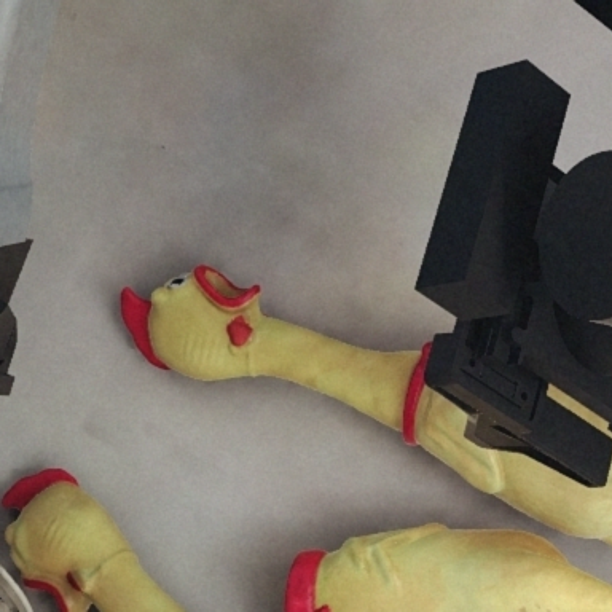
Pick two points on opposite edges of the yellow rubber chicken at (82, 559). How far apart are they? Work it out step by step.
Real span ≈ 4.4 cm
Edges: (44, 590), (120, 531)
Span in the image = √((120 − 44)² + (590 − 531)²) = 96 px
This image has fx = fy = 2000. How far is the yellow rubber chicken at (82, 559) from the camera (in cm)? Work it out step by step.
Distance = focal length × real span / span in the image = 2000 × 4.4 / 96 = 91.7 cm
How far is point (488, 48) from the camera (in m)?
1.057
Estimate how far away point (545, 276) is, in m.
0.673
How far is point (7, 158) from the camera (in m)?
0.742
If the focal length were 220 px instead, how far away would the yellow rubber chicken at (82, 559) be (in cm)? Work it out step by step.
Distance = focal length × real span / span in the image = 220 × 4.4 / 96 = 10.1 cm
